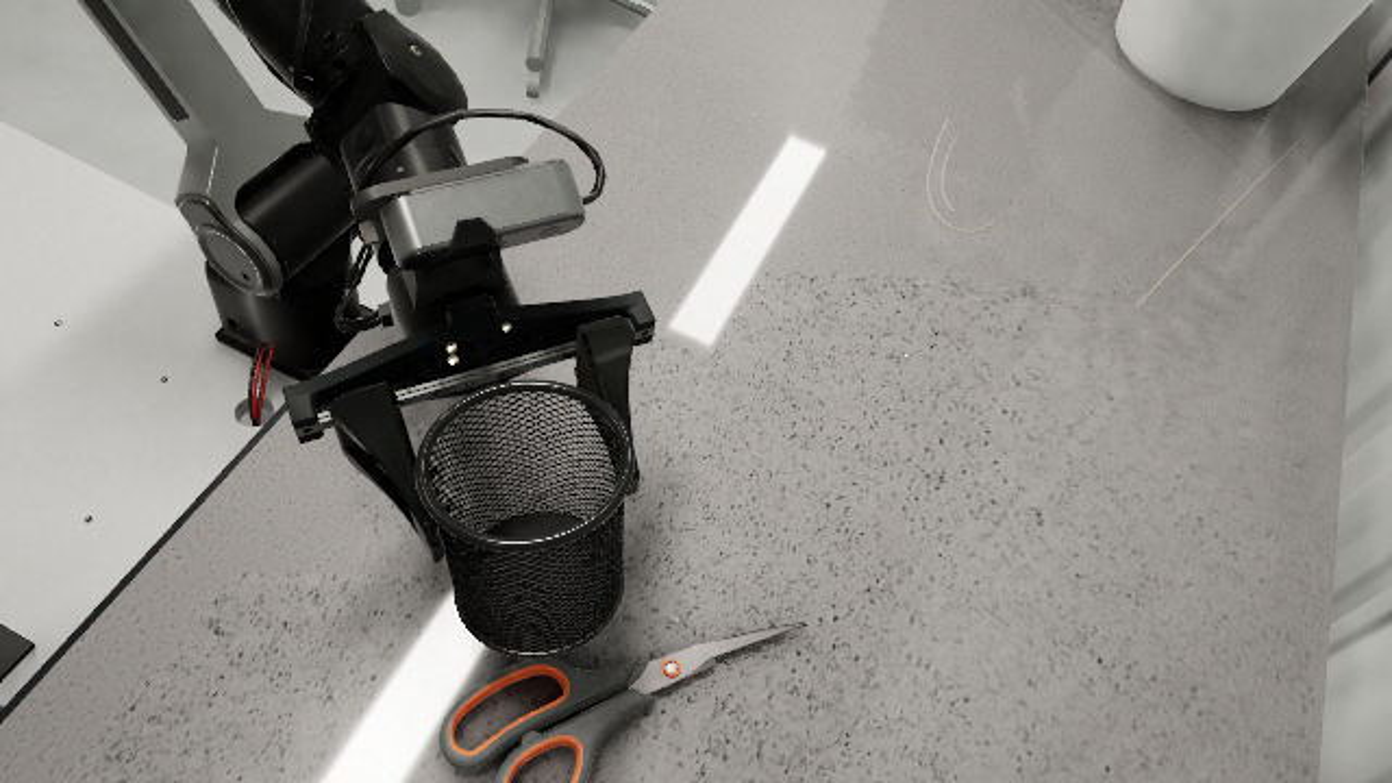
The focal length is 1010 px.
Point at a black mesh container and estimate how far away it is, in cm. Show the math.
Location: (523, 610)
Opposite edges: (525, 381), (525, 659)
Apparent size = 659 − 381 = 278 px
Real size ≈ 12.8 cm
Distance from the camera = focal length × real size ÷ apparent size = 1010 × 12.8 ÷ 278 = 46.5 cm
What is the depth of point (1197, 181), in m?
0.871
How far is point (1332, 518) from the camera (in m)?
0.673
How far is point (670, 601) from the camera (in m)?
0.560
